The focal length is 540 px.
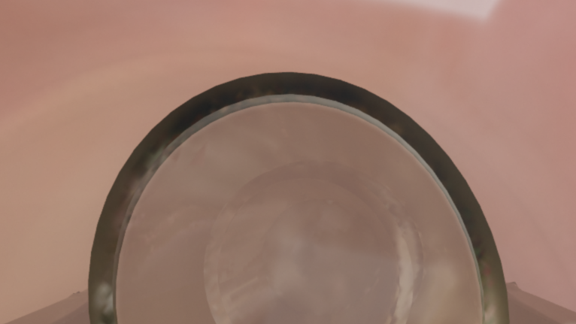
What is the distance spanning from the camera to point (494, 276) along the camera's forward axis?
7.8 centimetres

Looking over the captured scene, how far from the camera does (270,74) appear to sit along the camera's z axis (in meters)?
0.084

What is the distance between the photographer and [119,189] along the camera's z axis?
0.080m

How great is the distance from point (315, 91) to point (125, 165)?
0.031m

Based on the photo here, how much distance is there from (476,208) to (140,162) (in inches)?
1.99

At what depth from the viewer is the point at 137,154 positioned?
0.081 meters

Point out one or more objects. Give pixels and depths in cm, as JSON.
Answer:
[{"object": "metal ring", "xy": [146, 154], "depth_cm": 8.1}]

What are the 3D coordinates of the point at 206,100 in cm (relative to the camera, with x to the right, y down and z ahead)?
(-1.2, -0.9, 8.3)

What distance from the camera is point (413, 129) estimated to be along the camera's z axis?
0.271 ft

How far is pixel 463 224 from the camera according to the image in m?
0.080

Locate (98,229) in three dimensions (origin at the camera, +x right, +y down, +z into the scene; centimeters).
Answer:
(-2.7, 1.0, 7.8)

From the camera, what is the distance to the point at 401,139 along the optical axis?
8.3 centimetres

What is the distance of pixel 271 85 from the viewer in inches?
3.30
